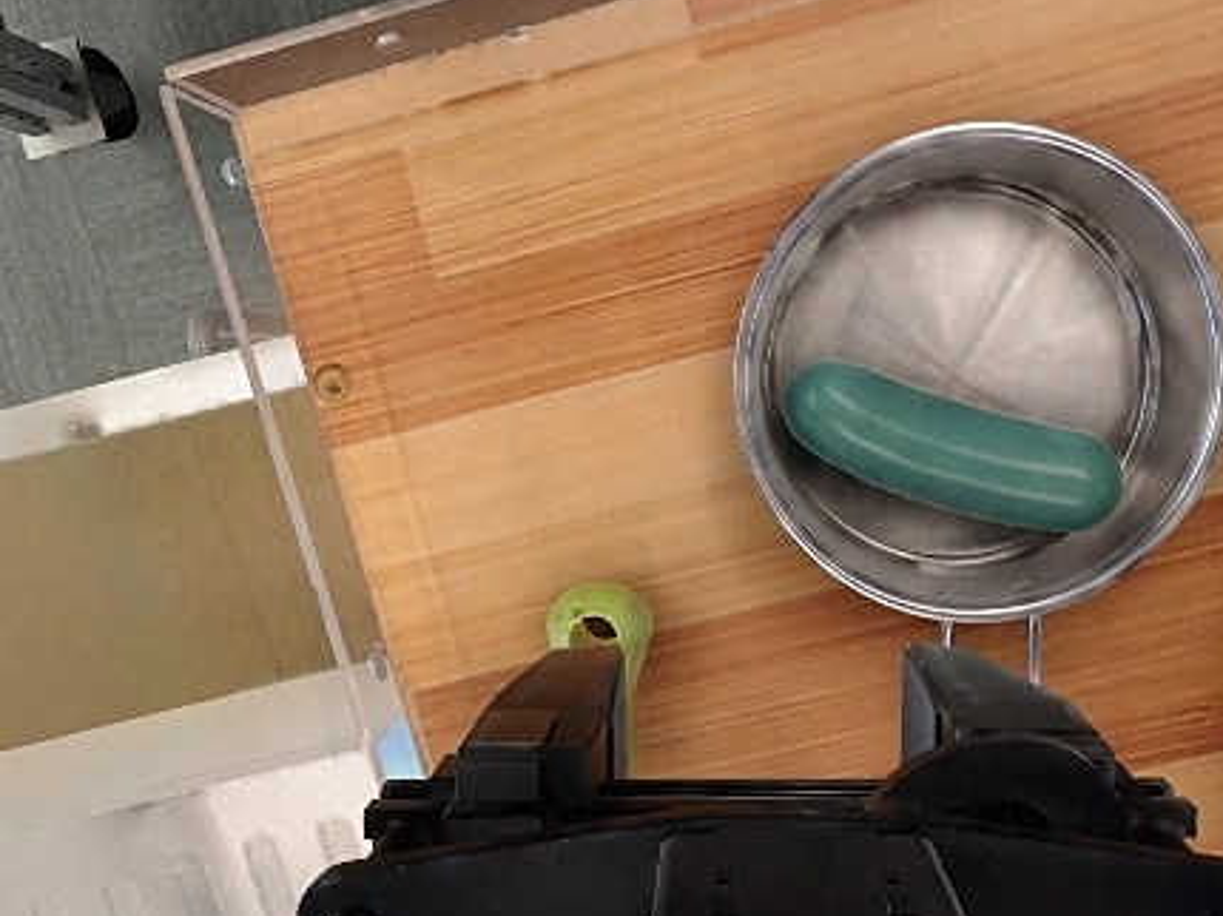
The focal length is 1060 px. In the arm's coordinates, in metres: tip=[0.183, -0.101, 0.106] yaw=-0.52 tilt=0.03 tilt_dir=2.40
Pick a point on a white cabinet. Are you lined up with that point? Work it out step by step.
White cabinet: pixel (209, 382)
Going straight down, the gripper lands at: (762, 610)
Offset right in the picture ≈ -0.168 m
Offset up in the picture ≈ 0.052 m
Picture right, in the arm's axes = (cos(yaw), sin(yaw)) = (cos(-0.52), sin(-0.52)) = (0.868, -0.497)
Picture up, in the arm's axes = (-sin(yaw), cos(yaw)) = (0.497, 0.868)
Move = offset right × picture right + offset up × picture up = -0.168 × (0.868, -0.497) + 0.052 × (0.497, 0.868) = (-0.120, 0.129) m
Target = tip + move = (0.183, -0.101) + (-0.120, 0.129) = (0.063, 0.028) m
Distance to move = √((-0.120)² + 0.129²) = 0.176 m
Lined up (within 0.02 m)? 0.176 ≥ 0.02, so no
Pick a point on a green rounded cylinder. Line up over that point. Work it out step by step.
Green rounded cylinder: pixel (979, 479)
Going straight down, the gripper lands at: (762, 610)
Offset right in the picture ≈ 0.044 m
Offset up in the picture ≈ 0.033 m
Picture right, in the arm's axes = (cos(yaw), sin(yaw)) = (cos(-0.52), sin(-0.52)) = (0.868, -0.497)
Picture up, in the arm's axes = (-sin(yaw), cos(yaw)) = (0.497, 0.868)
Move = offset right × picture right + offset up × picture up = 0.044 × (0.868, -0.497) + 0.033 × (0.497, 0.868) = (0.055, 0.007) m
Target = tip + move = (0.183, -0.101) + (0.055, 0.007) = (0.238, -0.094) m
Distance to move = √(0.055² + 0.007²) = 0.055 m
Lined up before the move (within 0.02 m)? 0.055 ≥ 0.02, so no
